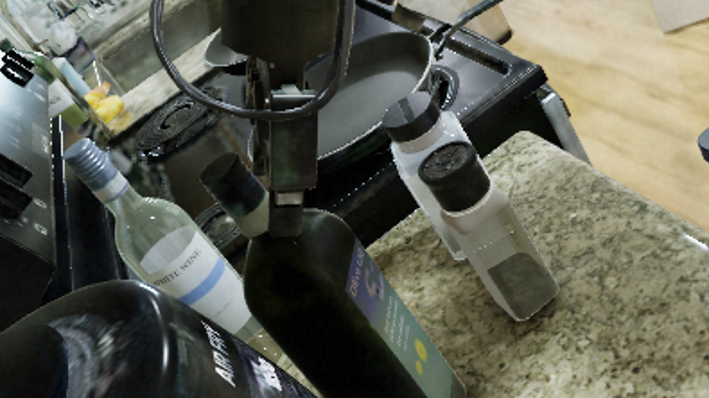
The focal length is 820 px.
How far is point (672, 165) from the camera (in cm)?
221.7
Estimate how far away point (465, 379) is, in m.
0.717
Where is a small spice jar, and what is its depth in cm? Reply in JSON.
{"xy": [525, 293], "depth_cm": 72.3}
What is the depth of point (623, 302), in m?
0.697
